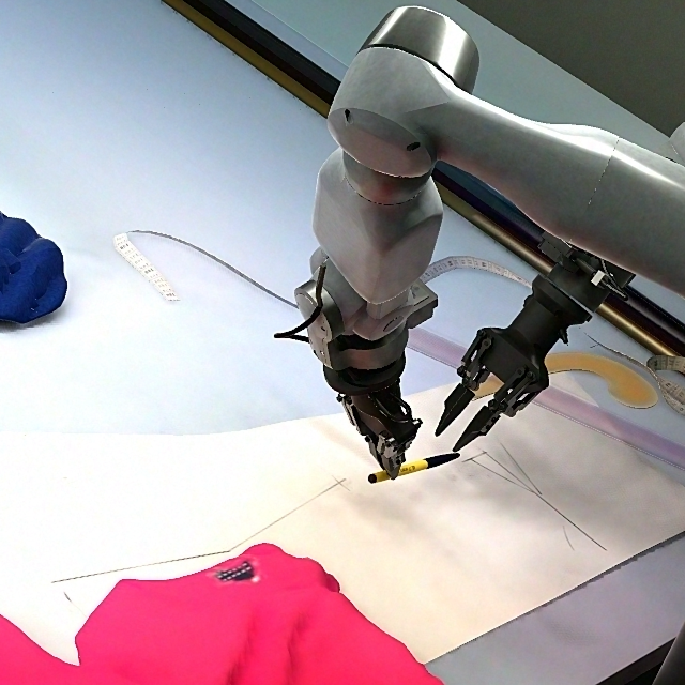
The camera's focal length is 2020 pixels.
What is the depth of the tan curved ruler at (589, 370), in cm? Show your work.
Real span ~ 14.1 cm
Opposite edges: (549, 354), (658, 399)
Span in pixels = sqrt((658 - 549)**2 + (399 - 354)**2) = 118 px
Distance = focal length * real span / span in pixels = 2020 * 14.1 / 118 = 241.4 cm
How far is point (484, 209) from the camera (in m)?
2.695
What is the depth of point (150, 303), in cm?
227.4
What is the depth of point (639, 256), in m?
1.484
